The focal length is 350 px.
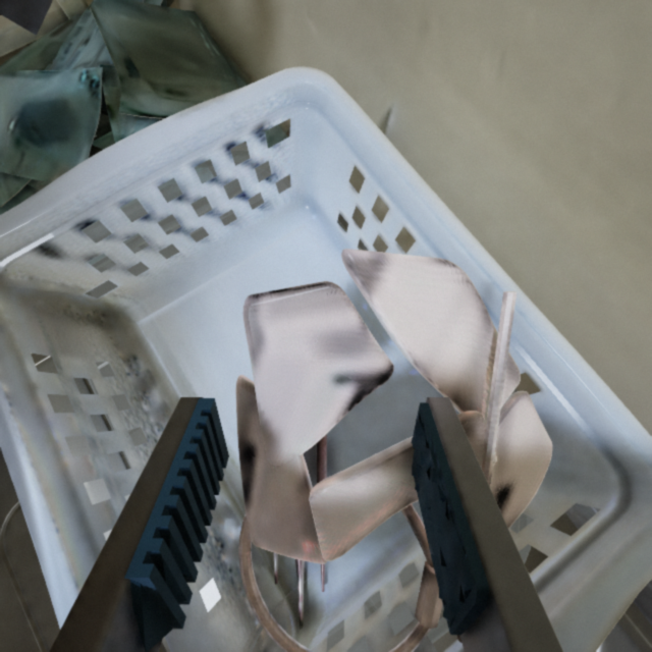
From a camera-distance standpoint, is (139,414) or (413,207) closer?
(413,207)

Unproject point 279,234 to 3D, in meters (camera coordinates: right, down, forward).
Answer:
(-0.031, -0.060, 0.229)

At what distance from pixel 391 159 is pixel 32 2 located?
0.415 ft

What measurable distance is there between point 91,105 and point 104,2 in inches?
4.36

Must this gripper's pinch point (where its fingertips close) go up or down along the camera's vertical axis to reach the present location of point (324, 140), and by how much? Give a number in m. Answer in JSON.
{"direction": "up", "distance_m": 0.127}

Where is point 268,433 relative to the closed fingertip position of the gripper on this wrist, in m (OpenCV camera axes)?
(-0.015, 0.004, 0.009)

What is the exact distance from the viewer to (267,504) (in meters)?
0.11

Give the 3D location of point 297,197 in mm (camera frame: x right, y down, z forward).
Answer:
(-18, -85, 229)

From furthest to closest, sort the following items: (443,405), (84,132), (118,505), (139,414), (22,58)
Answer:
(22,58)
(84,132)
(139,414)
(118,505)
(443,405)

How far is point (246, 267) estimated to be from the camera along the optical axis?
22.3 cm

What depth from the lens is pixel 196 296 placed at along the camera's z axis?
0.22 m

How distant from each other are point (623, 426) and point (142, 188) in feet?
0.73

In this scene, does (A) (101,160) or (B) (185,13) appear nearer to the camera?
(A) (101,160)

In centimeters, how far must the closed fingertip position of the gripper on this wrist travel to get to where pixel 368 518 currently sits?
2.9

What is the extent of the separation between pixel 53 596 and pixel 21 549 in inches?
11.21

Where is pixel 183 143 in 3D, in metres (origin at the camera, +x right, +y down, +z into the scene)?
(-0.067, -0.086, 0.163)

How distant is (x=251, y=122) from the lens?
17.3 centimetres

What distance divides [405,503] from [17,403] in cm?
14.8

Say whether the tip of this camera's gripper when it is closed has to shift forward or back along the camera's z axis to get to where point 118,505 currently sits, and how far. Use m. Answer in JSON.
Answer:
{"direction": "forward", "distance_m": 0.047}

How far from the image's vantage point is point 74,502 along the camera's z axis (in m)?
0.13

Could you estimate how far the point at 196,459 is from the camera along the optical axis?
0.256 ft

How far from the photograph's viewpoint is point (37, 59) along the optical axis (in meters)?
0.34

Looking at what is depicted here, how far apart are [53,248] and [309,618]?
0.22m

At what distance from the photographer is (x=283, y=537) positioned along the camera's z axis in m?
0.11

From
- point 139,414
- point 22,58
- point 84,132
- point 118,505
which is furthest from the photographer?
point 22,58

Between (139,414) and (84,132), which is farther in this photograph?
(84,132)

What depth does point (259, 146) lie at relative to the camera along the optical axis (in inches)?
7.23
